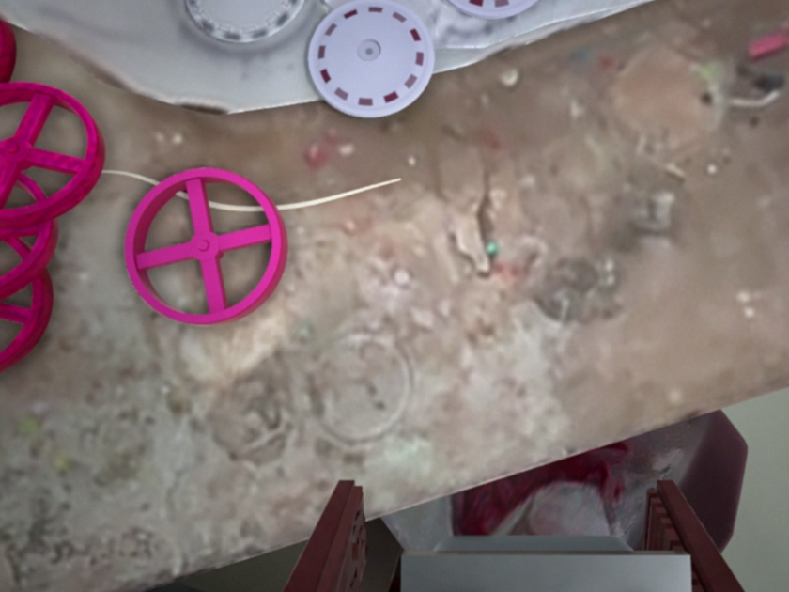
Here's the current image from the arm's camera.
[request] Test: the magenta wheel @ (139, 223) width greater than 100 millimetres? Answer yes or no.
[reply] No.
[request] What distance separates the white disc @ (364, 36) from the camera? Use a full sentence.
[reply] From the lens, the white disc @ (364, 36) is about 271 millimetres away.
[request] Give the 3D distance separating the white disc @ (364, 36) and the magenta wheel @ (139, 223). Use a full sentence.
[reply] The vector from the white disc @ (364, 36) to the magenta wheel @ (139, 223) has a length of 119 millimetres.
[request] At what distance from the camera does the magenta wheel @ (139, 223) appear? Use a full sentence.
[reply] The depth at the magenta wheel @ (139, 223) is 268 millimetres.
